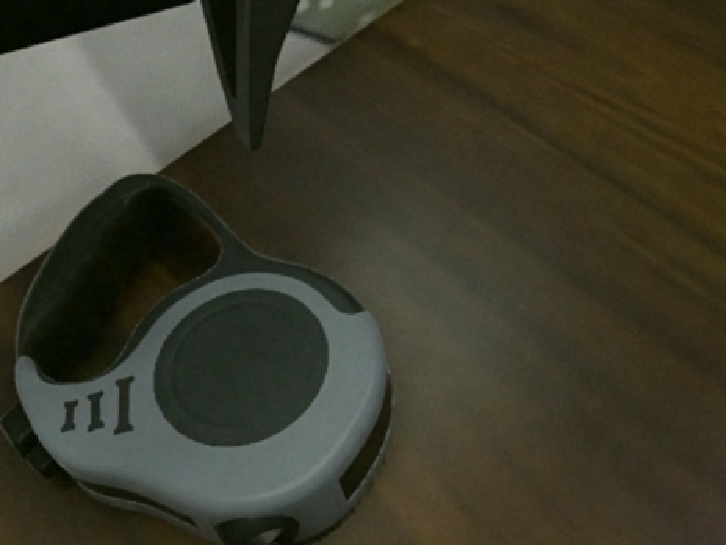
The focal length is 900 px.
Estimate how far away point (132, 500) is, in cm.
28.5
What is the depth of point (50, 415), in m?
0.285
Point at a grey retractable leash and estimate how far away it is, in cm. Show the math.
Location: (249, 376)
Opposite edges: (122, 508), (276, 260)
Span in pixels = √((276 - 122)² + (508 - 260)²) = 292 px
Physical span ≈ 9.3 cm
Depth = focal length · physical span / span in pixels = 900 · 9.3 / 292 = 28.7 cm
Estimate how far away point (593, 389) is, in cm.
30.4
